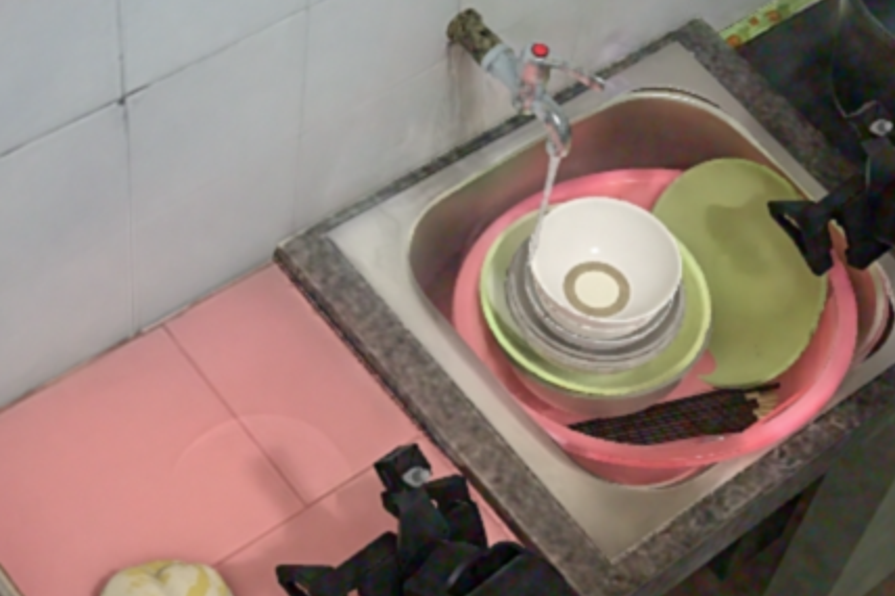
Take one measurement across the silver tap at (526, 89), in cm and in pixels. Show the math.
Physical span ≈ 14.0 cm
Edge pixels: (460, 12), (570, 141)
Span in pixels = sqrt((570 - 460)^2 + (141 - 12)^2) = 170 px
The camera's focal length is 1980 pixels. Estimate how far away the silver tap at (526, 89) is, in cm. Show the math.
Distance from the camera = focal length * physical span / span in pixels = 1980 * 14.0 / 170 = 163.1 cm
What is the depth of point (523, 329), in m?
1.712
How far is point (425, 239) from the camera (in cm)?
175.2
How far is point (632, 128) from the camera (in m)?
1.882
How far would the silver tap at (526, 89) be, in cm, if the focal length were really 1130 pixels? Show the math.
Distance from the camera = focal length * physical span / span in pixels = 1130 * 14.0 / 170 = 93.1 cm
